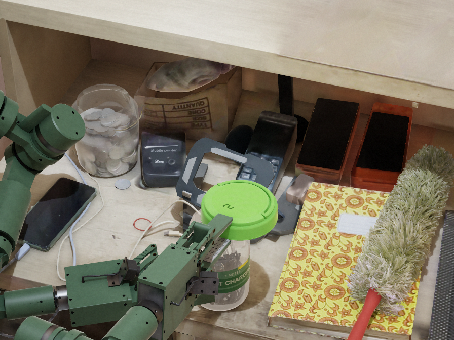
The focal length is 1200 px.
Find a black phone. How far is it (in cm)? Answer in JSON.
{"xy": [49, 218], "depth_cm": 200.0}
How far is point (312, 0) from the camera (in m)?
1.986
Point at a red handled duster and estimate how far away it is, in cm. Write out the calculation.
Pixel: (427, 187)
Edge pixels: (368, 231), (427, 258)
Span in the image = √((427 - 368)² + (258 - 231)²) = 65 px
Actual span ≈ 9.9 cm
Distance from the camera = focal length × actual span / span in the image = 1200 × 9.9 / 65 = 182.8 cm
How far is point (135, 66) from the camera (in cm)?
236.2
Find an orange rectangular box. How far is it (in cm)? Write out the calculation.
Pixel: (334, 135)
Edge pixels: (305, 133), (350, 146)
Span in the image = √((350 - 305)² + (146 - 133)²) = 47 px
Actual span ≈ 8.3 cm
Distance from the camera = focal length × actual span / span in the image = 1200 × 8.3 / 47 = 211.9 cm
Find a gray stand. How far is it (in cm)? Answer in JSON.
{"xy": [195, 196], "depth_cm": 197.7}
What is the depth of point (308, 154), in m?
2.089
